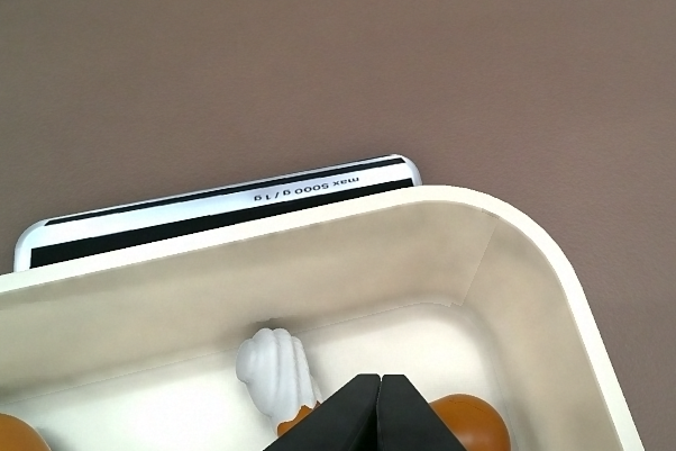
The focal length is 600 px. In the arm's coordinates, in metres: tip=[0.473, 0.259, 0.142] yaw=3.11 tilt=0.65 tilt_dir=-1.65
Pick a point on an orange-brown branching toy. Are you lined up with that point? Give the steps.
Orange-brown branching toy: pixel (282, 363)
Where the gripper would land if lowered vertically: (386, 427)
Offset right in the image ≈ -0.030 m
Offset up in the image ≈ 0.016 m
Image right, in the arm's axes = (cos(yaw), sin(yaw)) = (cos(3.11), sin(3.11)) = (-1.000, 0.032)
Image up, in the arm's axes = (-sin(yaw), cos(yaw)) = (-0.032, -1.000)
Move = offset right × image right + offset up × image up = -0.030 × (-1.000, 0.032) + 0.016 × (-0.032, -1.000) = (0.029, -0.017) m
Goal = tip + move = (0.473, 0.259) + (0.029, -0.017) = (0.502, 0.242) m
Distance to move = √(0.029² + (-0.017)²) = 0.034 m
Lined up (within 0.02 m)? 0.034 ≥ 0.02, so no
